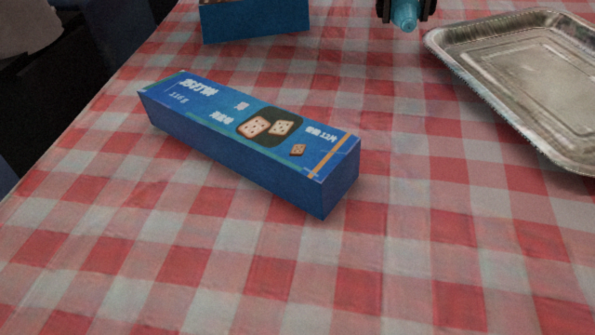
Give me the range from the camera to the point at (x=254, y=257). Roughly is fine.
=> 29 centimeters
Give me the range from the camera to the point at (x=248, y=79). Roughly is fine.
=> 46 centimeters
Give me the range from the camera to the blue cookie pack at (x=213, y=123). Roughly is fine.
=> 33 centimeters
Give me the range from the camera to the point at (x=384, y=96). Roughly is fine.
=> 42 centimeters
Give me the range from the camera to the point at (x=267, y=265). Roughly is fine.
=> 29 centimeters
